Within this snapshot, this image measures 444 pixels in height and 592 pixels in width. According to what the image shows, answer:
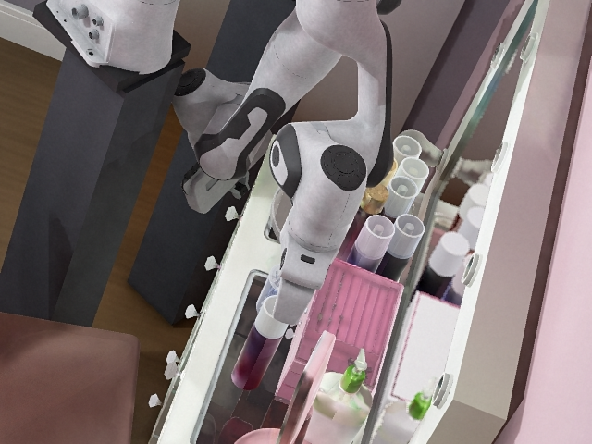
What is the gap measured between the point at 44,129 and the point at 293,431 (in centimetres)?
83.6

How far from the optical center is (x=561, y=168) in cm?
266.4

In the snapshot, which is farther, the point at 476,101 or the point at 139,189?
the point at 139,189

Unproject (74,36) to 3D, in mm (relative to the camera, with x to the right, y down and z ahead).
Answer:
(-359, -301, 3131)

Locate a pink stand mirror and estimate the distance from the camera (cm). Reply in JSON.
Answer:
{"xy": [290, 431], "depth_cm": 275.3}

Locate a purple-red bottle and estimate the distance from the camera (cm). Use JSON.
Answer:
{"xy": [256, 346], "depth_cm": 295.8}

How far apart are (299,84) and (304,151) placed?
0.41m

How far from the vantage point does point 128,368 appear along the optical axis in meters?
3.42

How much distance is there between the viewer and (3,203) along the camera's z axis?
4159 millimetres

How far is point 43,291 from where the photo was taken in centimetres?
352.2

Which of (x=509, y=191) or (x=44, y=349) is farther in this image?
(x=44, y=349)

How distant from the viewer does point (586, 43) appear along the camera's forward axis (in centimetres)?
286.3

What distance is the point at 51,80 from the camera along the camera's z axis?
4.45 metres

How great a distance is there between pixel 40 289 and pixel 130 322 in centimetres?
54.1

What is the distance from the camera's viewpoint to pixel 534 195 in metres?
2.52

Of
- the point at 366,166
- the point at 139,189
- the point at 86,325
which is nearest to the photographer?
the point at 366,166

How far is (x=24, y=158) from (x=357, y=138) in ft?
5.35

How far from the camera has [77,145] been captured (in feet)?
10.72

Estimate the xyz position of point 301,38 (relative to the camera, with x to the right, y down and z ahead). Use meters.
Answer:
(0.008, -0.290, 3.045)
